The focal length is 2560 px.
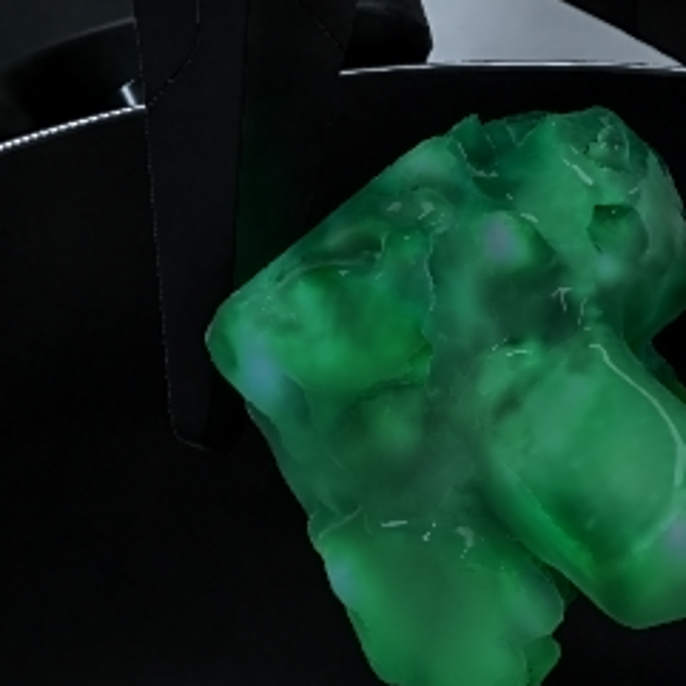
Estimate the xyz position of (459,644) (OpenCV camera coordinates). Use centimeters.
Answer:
(1.1, 2.9, 24.9)

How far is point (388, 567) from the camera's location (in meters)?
0.249

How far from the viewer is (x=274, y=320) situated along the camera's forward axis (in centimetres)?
25.0

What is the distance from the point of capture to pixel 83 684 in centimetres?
39.6

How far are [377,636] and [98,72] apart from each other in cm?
15.3

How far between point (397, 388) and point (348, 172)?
0.133 meters

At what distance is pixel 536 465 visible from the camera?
248 millimetres

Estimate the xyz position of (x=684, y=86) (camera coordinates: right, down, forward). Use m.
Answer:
(0.050, -0.037, 0.372)

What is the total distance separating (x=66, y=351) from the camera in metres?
0.376

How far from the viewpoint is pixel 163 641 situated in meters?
0.403

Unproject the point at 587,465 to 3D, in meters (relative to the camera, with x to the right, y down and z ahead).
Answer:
(0.024, 0.012, 0.246)

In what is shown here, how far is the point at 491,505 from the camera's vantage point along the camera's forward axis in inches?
9.93

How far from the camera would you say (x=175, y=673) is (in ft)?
1.320

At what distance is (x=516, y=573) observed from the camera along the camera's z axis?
24.7cm
